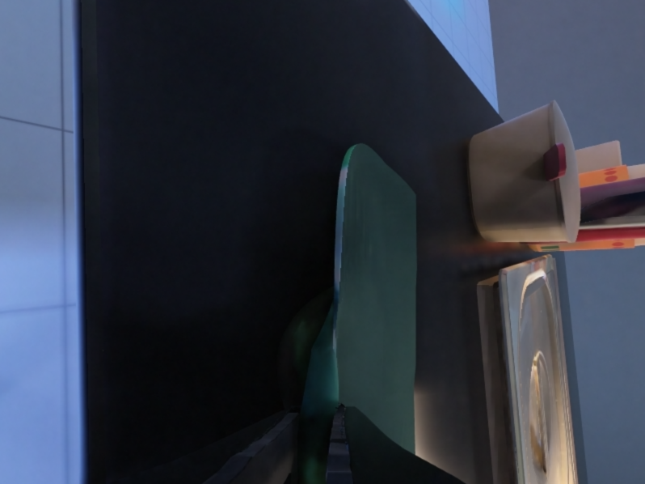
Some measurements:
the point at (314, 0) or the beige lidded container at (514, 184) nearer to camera Should be the point at (314, 0).
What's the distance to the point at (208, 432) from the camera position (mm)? 74 mm from the camera.
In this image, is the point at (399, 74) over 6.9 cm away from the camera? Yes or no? Yes
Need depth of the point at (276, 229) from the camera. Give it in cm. About 9.2 cm.
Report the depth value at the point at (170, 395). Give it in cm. About 7.0 cm from the camera.
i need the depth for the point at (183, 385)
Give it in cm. It's about 7.1 cm away.
